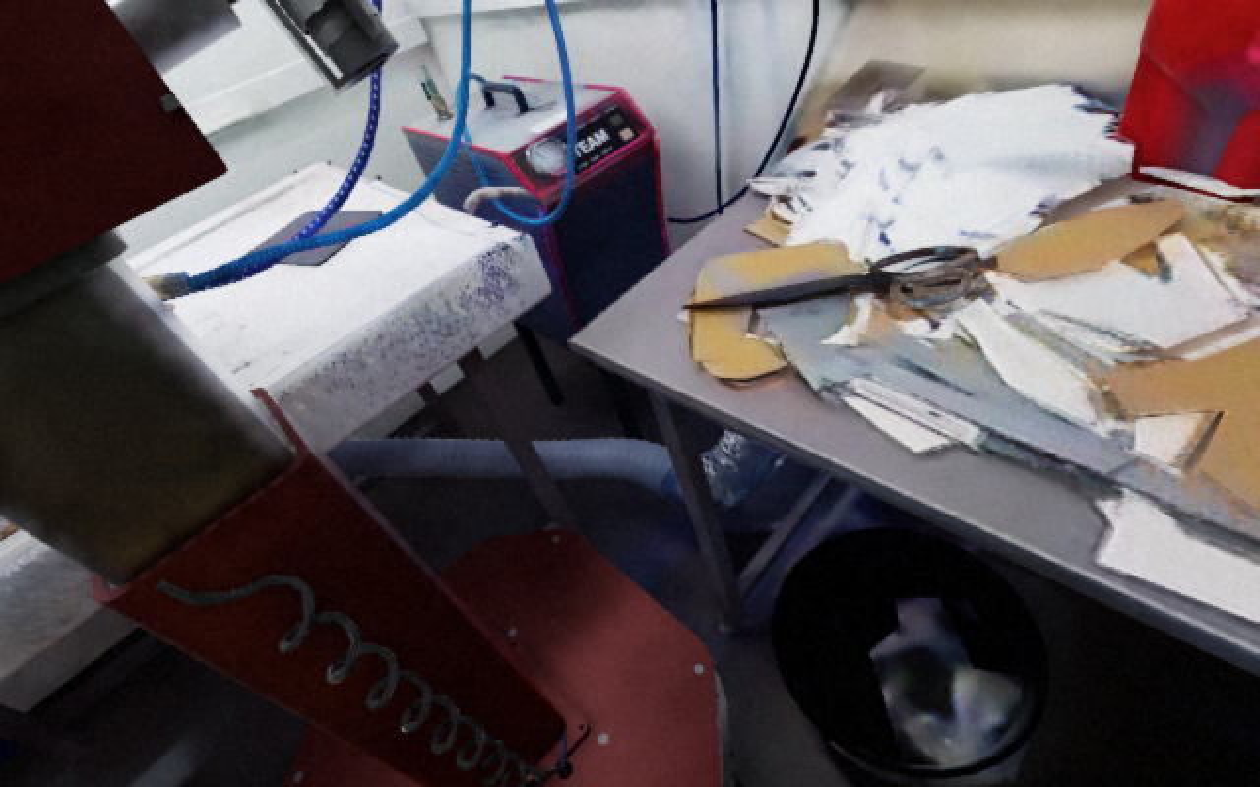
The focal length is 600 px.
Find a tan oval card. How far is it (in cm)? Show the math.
Pixel: (1138, 223)
Edges: (1003, 271), (1185, 210)
Size in pixels = √((1185 − 1003)² + (271 − 210)²) = 192 px
Physical size ≈ 18.1 cm
Distance from the camera = focal length × physical size ÷ size in pixels = 600 × 18.1 ÷ 192 = 56.6 cm
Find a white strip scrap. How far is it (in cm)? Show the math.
Pixel: (951, 423)
Edges: (854, 378), (978, 434)
Size in pixels = √((978 − 854)² + (434 − 378)²) = 136 px
Physical size ≈ 11.0 cm
Distance from the camera = focal length × physical size ÷ size in pixels = 600 × 11.0 ÷ 136 = 48.5 cm
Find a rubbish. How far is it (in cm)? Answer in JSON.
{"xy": [920, 656], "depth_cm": 84.1}
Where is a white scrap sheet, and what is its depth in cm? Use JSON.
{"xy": [1192, 294], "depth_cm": 50.0}
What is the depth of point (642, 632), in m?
0.811
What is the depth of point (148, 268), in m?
1.024
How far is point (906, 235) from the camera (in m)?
0.654
